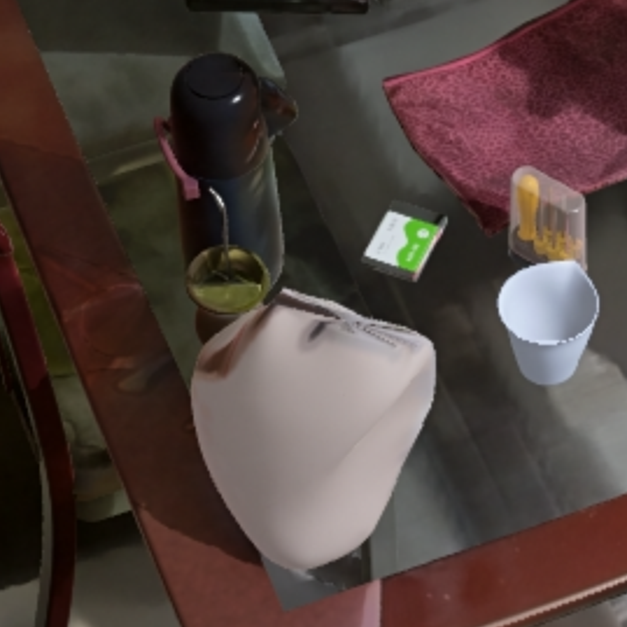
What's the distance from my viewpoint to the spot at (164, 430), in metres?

Approximately 4.07 m.

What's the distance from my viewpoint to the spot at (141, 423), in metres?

Approximately 4.08 m.

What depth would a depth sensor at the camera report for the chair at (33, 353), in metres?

Approximately 4.14 m.

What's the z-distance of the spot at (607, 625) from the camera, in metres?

Approximately 4.81 m.

